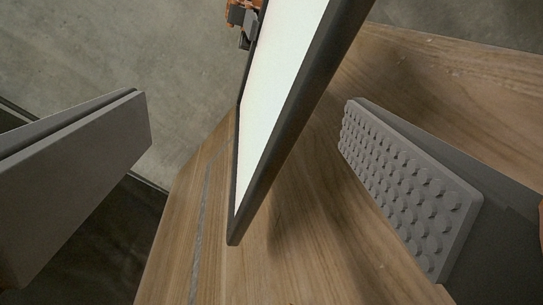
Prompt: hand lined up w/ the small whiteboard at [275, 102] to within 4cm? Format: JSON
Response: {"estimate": true}

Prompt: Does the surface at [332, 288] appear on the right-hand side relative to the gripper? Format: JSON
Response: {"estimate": true}

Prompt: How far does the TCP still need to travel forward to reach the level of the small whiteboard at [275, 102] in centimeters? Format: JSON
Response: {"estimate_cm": 7.0}

